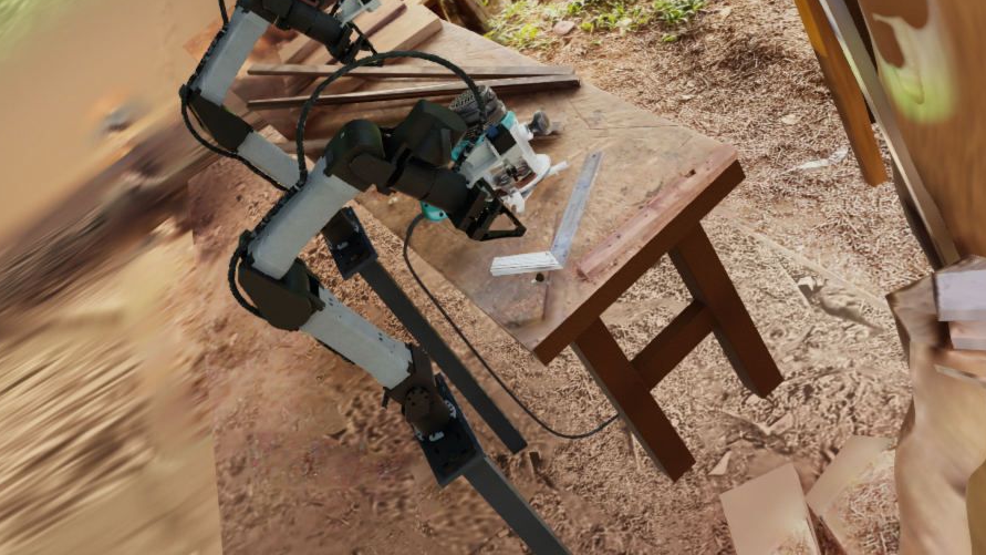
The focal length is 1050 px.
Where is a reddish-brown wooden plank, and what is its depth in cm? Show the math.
Location: (626, 236)
Endpoints: (582, 271), (734, 147)
Span in pixels = sqrt((734 - 582)^2 + (271 - 147)^2) = 196 px
Actual span: about 34.0 cm
Distance from the camera = focal length * actual span / span in pixels = 1050 * 34.0 / 196 = 182.1 cm
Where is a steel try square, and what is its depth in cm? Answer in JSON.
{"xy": [539, 263], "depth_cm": 184.0}
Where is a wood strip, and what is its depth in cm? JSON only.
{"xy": [334, 99], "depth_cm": 256.4}
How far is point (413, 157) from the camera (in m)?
1.380
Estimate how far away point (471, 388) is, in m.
2.478
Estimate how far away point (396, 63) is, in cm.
266.1
